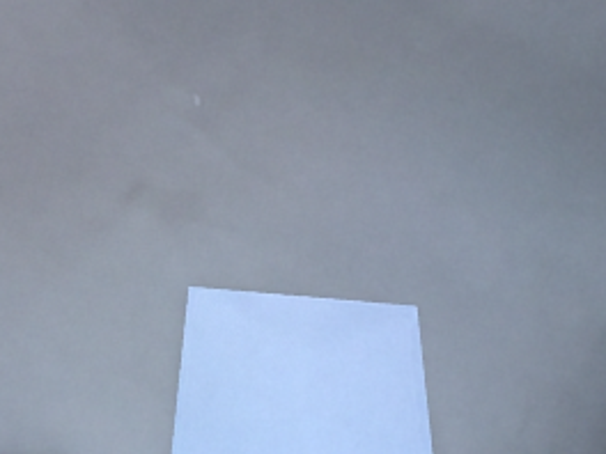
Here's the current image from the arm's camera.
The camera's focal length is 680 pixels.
camera depth of the spot at (379,425)	0.27 metres.
the spot at (299,340) depth	0.28 metres.
3D dist the spot at (299,340) to the spot at (382,425)	0.05 metres.
